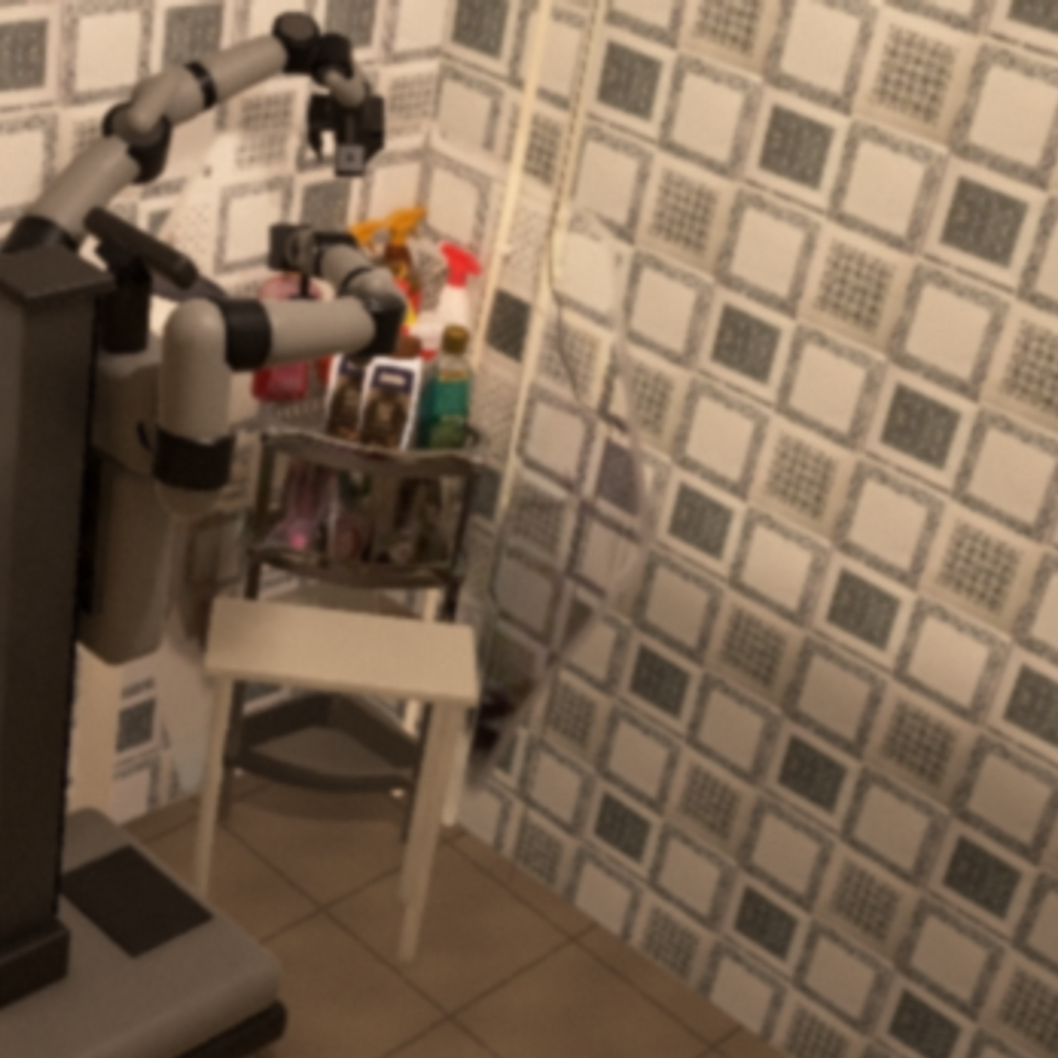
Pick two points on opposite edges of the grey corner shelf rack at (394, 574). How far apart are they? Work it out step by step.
Physical span ≈ 33.7 cm
Edges: (256, 490), (472, 516)
Apparent span = √((472 - 256)² + (516 - 490)²) = 218 px
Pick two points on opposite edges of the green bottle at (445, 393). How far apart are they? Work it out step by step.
Physical span ≈ 15.2 cm
Edges: (438, 447), (451, 354)
Apparent span = √((451 - 438)² + (447 - 354)²) = 94 px
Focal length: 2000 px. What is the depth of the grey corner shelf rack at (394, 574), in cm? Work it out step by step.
Distance from the camera = focal length × physical span / apparent span = 2000 × 33.7 / 218 = 309.2 cm
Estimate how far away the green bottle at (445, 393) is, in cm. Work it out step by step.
Distance from the camera = focal length × physical span / apparent span = 2000 × 15.2 / 94 = 323.4 cm
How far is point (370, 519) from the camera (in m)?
3.183
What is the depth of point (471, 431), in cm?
313.6
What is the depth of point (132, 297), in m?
2.323
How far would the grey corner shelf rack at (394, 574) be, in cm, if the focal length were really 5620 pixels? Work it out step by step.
Distance from the camera = focal length × physical span / apparent span = 5620 × 33.7 / 218 = 868.8 cm
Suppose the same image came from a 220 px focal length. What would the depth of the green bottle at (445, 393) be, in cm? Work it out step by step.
Distance from the camera = focal length × physical span / apparent span = 220 × 15.2 / 94 = 35.6 cm
